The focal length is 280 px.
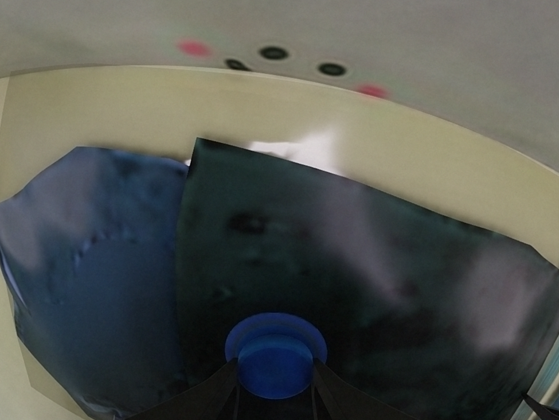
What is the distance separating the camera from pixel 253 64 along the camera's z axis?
0.373 ft

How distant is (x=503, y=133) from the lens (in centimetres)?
11.0

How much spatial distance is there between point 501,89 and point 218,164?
0.382 feet

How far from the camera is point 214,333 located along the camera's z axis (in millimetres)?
126

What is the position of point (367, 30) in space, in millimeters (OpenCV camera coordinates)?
(27, -55, 69)

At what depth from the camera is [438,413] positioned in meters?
0.116

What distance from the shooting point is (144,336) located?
0.127 m

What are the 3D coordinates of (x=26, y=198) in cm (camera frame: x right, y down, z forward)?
(-15.2, -0.7, 11.5)

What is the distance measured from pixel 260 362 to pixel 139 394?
0.331ft

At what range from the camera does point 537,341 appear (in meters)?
0.113

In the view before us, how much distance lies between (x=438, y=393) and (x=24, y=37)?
287mm

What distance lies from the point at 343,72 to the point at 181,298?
0.413 feet

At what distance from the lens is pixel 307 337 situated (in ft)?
0.404

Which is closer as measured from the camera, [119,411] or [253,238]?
[253,238]

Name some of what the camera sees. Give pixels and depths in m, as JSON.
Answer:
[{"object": "blue valve cap", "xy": [268, 373], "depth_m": 0.111}]

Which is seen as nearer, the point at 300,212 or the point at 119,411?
the point at 300,212

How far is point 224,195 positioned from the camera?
0.366 feet

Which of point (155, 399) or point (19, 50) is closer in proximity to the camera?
point (19, 50)
